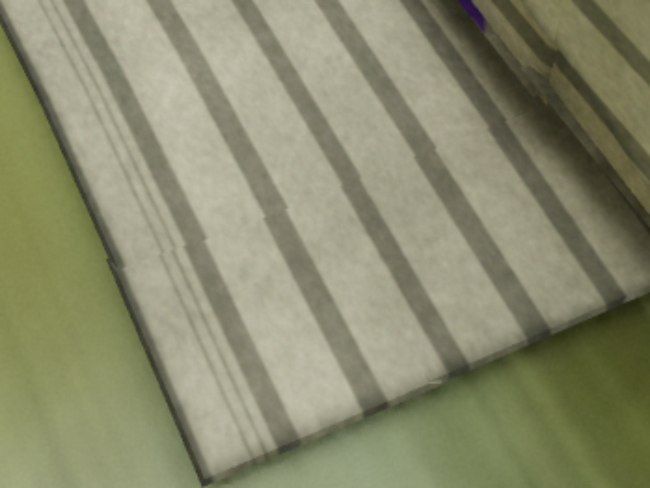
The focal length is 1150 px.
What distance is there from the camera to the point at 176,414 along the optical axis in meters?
0.31

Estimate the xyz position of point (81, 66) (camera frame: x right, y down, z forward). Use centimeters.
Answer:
(-8.0, -5.8, 36.4)

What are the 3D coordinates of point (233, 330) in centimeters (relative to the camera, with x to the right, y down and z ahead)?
(-2.6, 2.4, 32.6)

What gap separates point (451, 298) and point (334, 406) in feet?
0.16

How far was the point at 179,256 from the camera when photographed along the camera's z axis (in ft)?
1.10

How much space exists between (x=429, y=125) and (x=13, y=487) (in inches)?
6.50

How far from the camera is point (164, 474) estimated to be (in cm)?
31.0

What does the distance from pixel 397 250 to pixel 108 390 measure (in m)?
0.09

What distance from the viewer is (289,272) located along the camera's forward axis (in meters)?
0.34

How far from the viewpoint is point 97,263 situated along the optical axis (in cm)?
33.7

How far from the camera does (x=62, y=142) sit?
1.148ft

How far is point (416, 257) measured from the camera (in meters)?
0.34

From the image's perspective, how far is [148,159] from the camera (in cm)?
35.0

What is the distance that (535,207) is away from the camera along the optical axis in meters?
0.35

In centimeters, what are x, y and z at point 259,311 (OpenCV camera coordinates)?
(-1.9, 1.9, 32.9)
